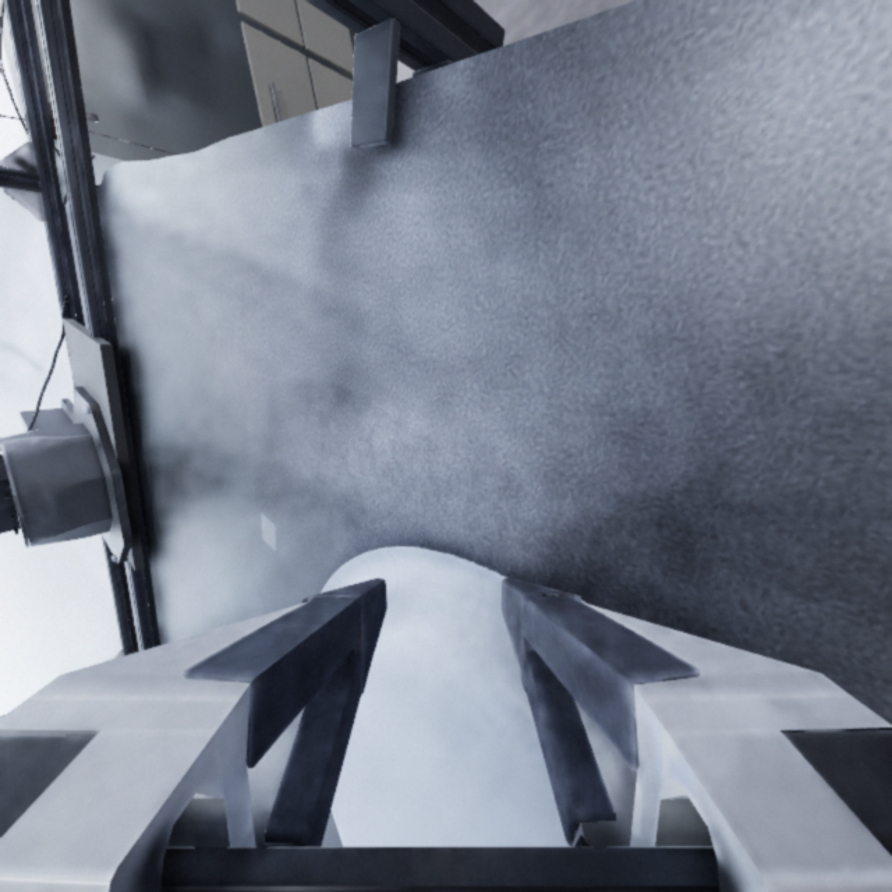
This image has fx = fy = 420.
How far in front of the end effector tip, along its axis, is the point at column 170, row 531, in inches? 11.9 inches
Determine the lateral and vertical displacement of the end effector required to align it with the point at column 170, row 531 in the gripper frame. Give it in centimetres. 28.8 centimetres to the left / 10.9 centimetres down
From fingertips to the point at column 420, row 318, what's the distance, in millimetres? 90 millimetres
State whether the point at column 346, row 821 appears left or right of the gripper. Left
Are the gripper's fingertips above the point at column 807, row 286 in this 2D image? No
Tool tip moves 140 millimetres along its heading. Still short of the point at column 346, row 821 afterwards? No
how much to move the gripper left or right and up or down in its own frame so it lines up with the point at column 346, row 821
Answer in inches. 2.0 inches to the left / 6.5 inches down
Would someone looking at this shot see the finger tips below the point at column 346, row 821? No
